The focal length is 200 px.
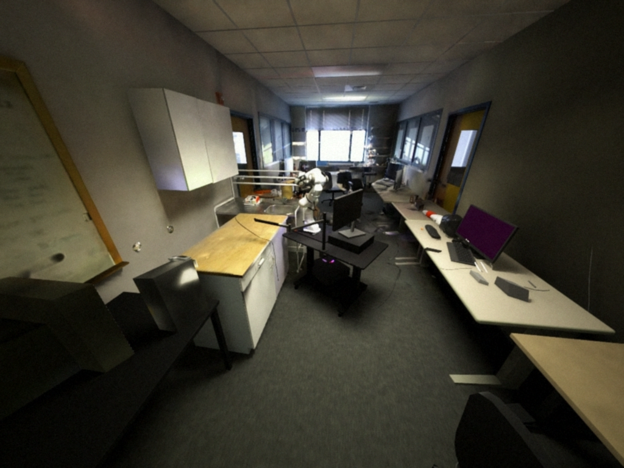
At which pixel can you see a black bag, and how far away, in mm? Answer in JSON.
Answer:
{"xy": [451, 222], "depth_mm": 2303}

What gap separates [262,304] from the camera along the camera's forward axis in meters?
1.901

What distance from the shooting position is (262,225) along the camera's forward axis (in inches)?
88.15

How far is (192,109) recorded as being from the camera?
1748 millimetres

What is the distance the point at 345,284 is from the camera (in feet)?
8.303

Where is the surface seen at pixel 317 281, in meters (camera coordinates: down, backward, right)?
(0.622, -2.596, 0.068)

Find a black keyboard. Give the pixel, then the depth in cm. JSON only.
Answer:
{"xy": [456, 253], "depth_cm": 200.4}

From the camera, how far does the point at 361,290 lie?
2449 millimetres

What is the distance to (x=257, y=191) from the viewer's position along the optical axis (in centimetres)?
378.5

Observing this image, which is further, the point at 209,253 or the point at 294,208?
the point at 294,208

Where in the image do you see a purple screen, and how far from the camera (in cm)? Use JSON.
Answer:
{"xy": [476, 219], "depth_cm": 200.8}

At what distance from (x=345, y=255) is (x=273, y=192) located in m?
2.172

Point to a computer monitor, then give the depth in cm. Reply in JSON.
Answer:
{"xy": [347, 209], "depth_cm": 183.5}

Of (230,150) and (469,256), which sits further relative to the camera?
(230,150)

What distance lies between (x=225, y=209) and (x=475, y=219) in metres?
2.995

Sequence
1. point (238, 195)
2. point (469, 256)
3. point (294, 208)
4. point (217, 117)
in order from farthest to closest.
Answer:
point (238, 195) > point (294, 208) > point (217, 117) > point (469, 256)

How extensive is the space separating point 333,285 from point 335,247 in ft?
2.177

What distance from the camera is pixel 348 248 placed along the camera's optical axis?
2.027 m

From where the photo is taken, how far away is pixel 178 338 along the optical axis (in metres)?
1.145

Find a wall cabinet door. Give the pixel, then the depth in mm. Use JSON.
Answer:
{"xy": [184, 109], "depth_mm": 1657}

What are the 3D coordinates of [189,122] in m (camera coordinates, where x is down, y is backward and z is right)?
(-0.972, -1.713, -1.067)

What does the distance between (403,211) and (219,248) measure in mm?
2846
